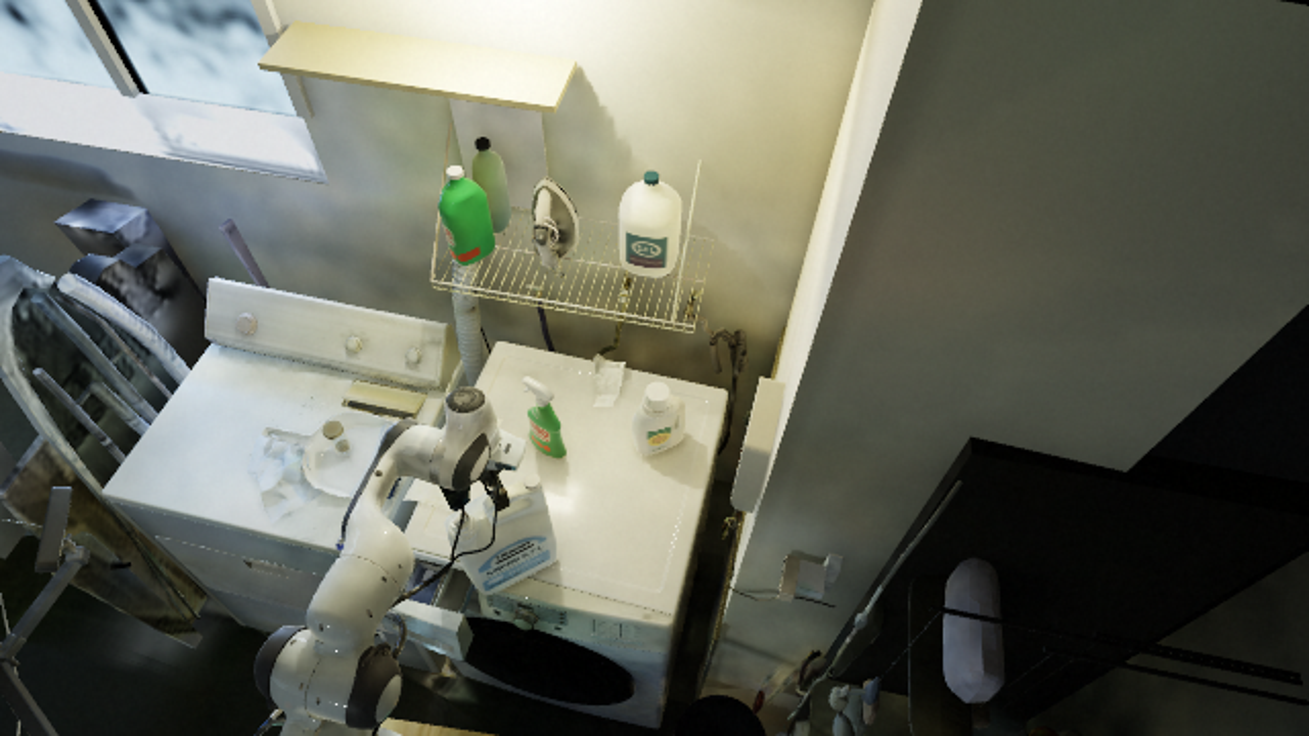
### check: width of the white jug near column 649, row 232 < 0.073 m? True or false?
false

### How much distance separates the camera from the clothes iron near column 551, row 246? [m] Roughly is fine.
Seen from the camera, the clothes iron near column 551, row 246 lies at a depth of 2.0 m.

